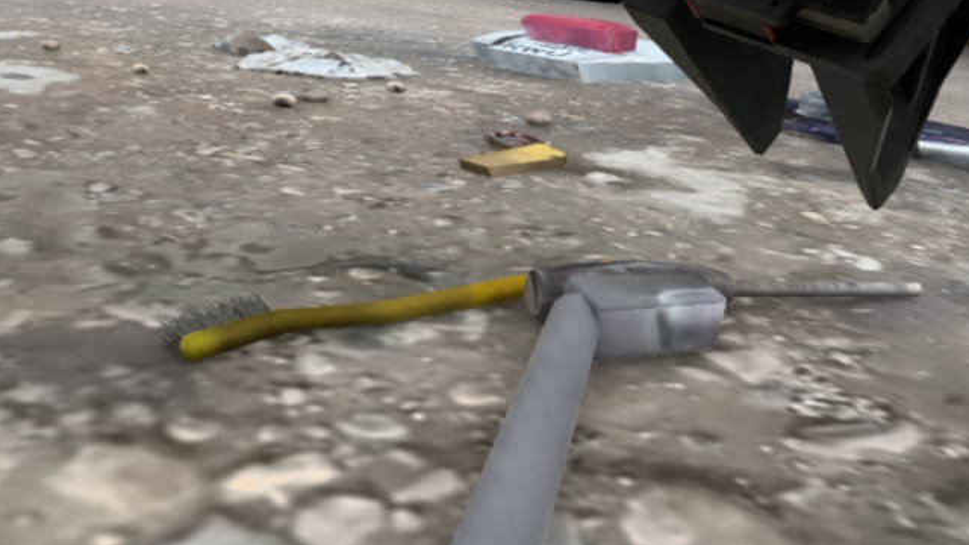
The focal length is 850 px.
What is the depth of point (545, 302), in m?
0.399
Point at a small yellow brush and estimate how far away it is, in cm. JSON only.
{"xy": [264, 320], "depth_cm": 35.2}
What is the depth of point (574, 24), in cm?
139.5
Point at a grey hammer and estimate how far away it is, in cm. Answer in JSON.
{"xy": [685, 315], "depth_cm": 38.2}
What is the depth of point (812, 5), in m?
0.206
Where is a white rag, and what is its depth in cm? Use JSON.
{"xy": [305, 62], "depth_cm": 109.7}
